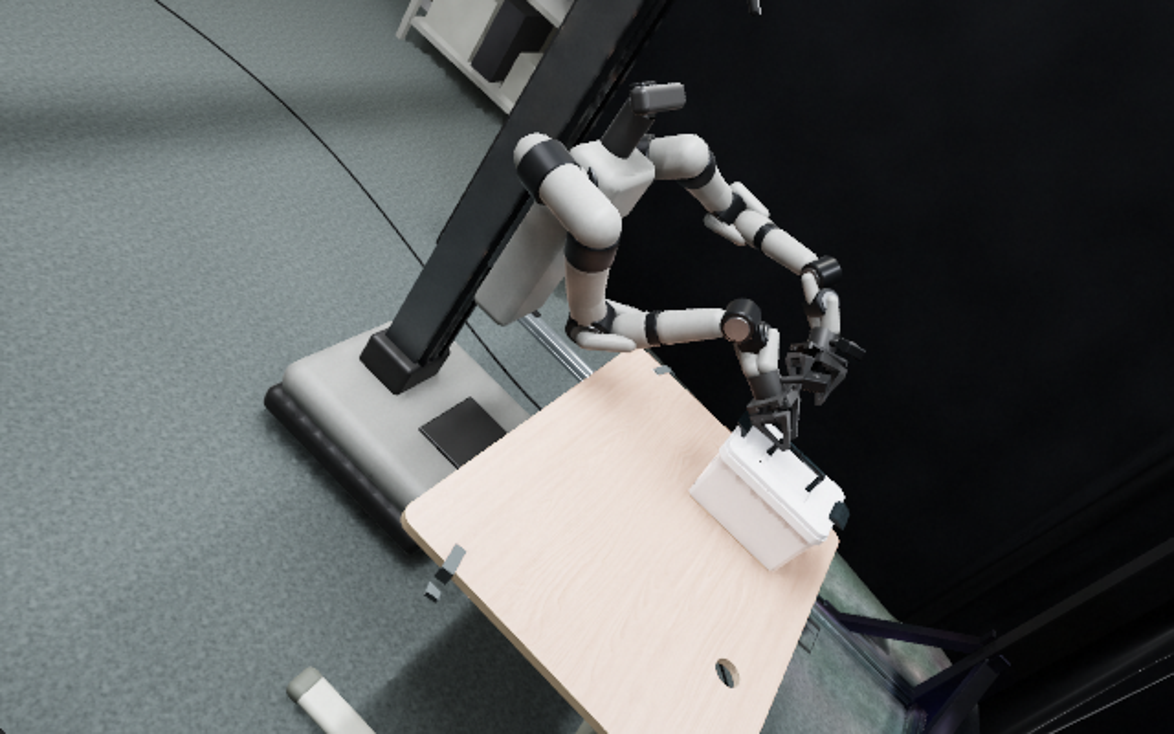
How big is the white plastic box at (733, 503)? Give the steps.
Actual size ~ 21.8 cm
Edges: (702, 473), (790, 559)
Size in pixels = sqrt((790 - 702)**2 + (559 - 473)**2) = 123 px
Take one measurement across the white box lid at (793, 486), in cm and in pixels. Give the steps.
Actual size ~ 23.9 cm
Edges: (734, 429), (832, 523)
Size in pixels = sqrt((832 - 734)**2 + (523 - 429)**2) = 136 px
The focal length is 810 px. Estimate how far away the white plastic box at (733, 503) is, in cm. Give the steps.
Depth = focal length * actual size / size in pixels = 810 * 21.8 / 123 = 143.6 cm
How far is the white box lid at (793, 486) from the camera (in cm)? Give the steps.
Depth = focal length * actual size / size in pixels = 810 * 23.9 / 136 = 142.3 cm
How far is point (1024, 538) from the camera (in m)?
2.15
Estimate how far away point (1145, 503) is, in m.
2.05
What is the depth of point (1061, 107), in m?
1.85
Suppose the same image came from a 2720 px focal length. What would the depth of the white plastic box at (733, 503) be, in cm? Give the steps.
Depth = focal length * actual size / size in pixels = 2720 * 21.8 / 123 = 482.1 cm
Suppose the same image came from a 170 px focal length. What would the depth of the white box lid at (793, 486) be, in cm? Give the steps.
Depth = focal length * actual size / size in pixels = 170 * 23.9 / 136 = 29.9 cm
